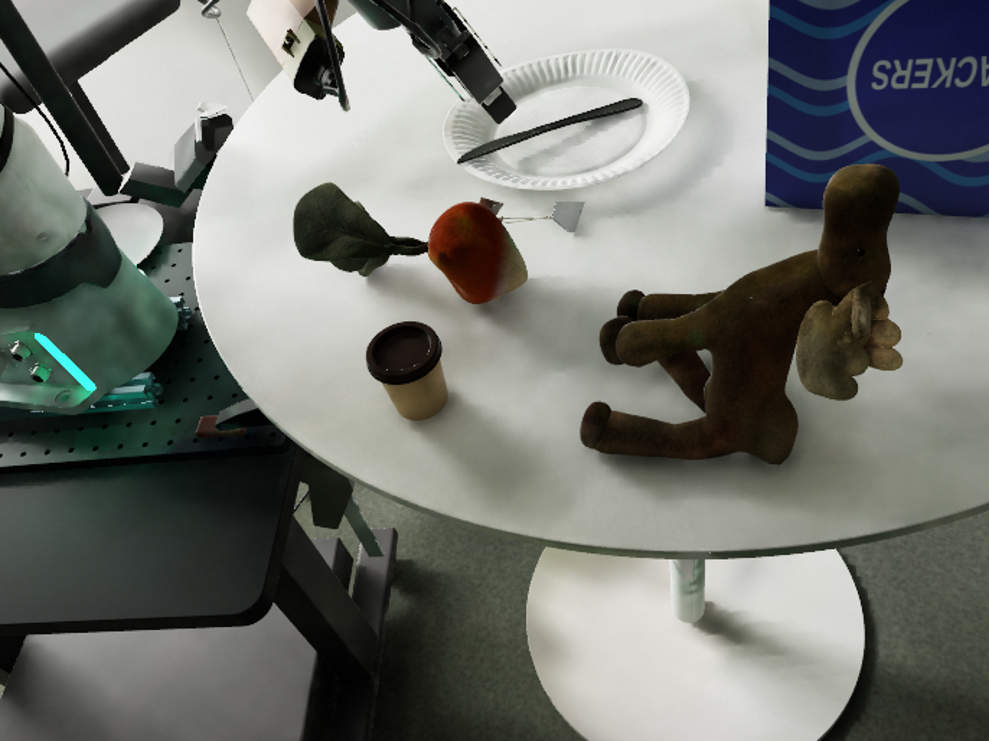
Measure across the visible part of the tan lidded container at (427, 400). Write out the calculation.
True size: about 3.9 cm
Edges: (393, 404), (446, 384)
Size in the image = sqrt((446 - 393)^2 + (404 - 384)^2) = 57 px
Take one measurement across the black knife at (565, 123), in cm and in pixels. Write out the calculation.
True size: about 18.0 cm
Edges: (461, 156), (641, 100)
Size in the image = sqrt((641 - 461)^2 + (156 - 100)^2) = 189 px
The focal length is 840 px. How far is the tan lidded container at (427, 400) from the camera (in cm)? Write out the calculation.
Depth = focal length * true size / size in the image = 840 * 3.9 / 57 = 57.5 cm
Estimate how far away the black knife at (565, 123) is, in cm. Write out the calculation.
Depth = focal length * true size / size in the image = 840 * 18.0 / 189 = 80.0 cm
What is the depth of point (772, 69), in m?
0.571
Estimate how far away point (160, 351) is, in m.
0.811
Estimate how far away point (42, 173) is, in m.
0.678
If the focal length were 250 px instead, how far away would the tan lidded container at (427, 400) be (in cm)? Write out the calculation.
Depth = focal length * true size / size in the image = 250 * 3.9 / 57 = 17.1 cm
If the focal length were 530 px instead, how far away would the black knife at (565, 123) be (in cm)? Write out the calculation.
Depth = focal length * true size / size in the image = 530 * 18.0 / 189 = 50.5 cm
